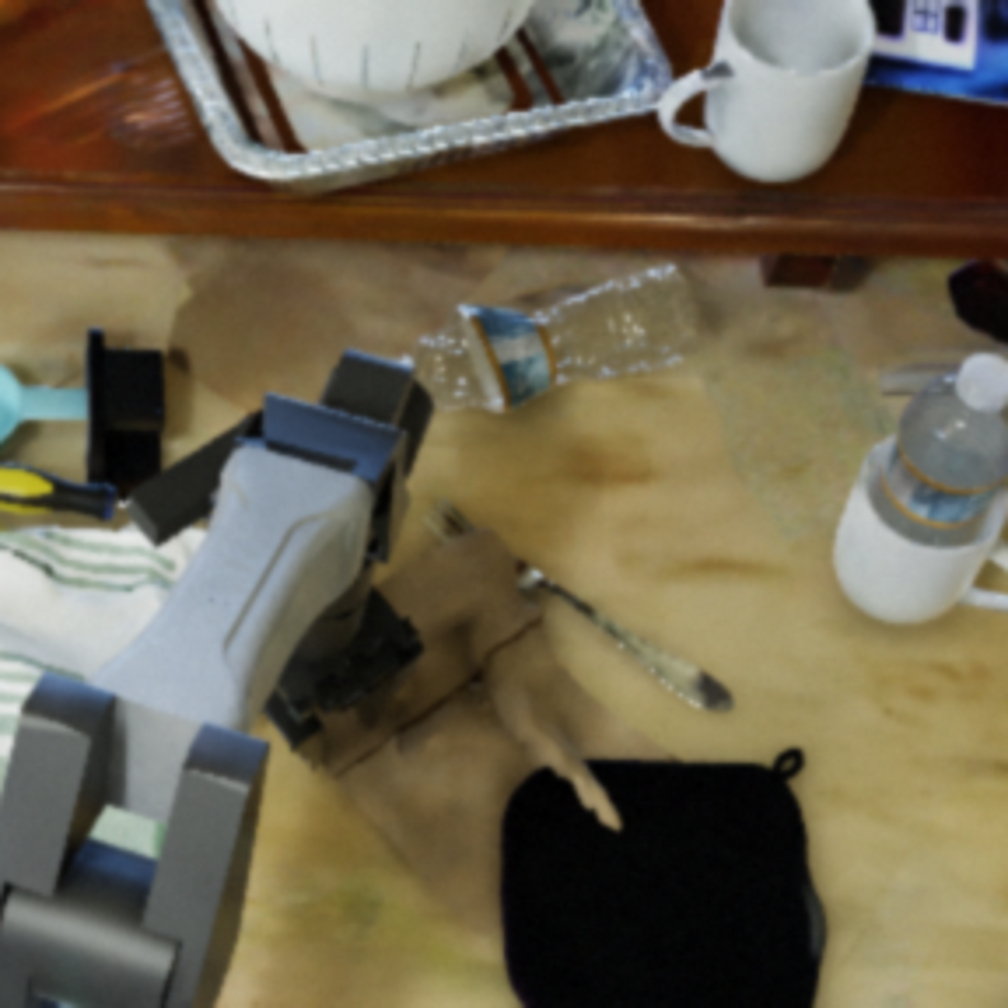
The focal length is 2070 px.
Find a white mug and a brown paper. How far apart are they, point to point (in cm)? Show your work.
White mug: pixel (799, 96), depth ~ 111.7 cm
Brown paper: pixel (463, 603), depth ~ 120.2 cm
Gap across the image ~ 32.8 cm
Depth gap = 120.2 - 111.7 = 8.5 cm
Total distance = sqrt(gap across the image**2 + depth gap**2) = sqrt(32.8**2 + 8.5**2) = 33.9 cm
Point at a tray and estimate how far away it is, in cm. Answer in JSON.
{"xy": [600, 57], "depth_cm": 120.4}
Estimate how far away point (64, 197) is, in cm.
119.7
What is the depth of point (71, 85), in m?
1.234
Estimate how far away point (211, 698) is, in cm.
77.2
